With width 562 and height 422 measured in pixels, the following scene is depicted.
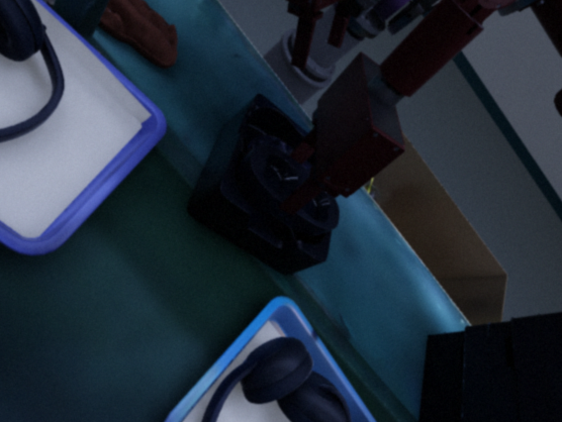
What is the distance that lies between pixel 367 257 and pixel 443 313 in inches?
10.22

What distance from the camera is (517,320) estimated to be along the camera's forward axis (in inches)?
26.95

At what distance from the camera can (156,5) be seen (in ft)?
2.077

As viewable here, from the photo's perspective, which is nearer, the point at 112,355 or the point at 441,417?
the point at 112,355

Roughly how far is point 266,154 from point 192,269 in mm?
181

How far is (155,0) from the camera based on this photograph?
0.636 metres

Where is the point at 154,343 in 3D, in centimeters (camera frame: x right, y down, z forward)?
(-14.5, 15.2, 43.9)

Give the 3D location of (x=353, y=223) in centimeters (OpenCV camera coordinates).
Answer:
(14.4, 2.4, 78.0)

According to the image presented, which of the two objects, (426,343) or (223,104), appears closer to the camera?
(223,104)

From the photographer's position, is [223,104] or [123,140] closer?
[123,140]

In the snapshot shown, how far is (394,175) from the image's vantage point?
1304 millimetres

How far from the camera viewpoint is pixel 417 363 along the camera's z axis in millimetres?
754

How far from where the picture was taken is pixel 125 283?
439 mm

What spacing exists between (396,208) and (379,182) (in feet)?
0.371

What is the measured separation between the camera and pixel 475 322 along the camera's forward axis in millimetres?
1230

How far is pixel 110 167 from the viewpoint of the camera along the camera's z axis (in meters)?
0.463

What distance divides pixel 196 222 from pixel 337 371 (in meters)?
0.295

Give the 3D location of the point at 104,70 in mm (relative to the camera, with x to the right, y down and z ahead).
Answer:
(-227, -180, 485)

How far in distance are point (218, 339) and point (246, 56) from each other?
526 millimetres

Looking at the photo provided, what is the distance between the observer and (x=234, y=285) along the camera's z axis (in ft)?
1.767

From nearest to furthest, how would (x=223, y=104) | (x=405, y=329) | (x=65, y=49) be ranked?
(x=65, y=49)
(x=223, y=104)
(x=405, y=329)

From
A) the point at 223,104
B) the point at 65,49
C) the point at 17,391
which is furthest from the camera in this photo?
the point at 223,104

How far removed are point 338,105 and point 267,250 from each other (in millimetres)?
222
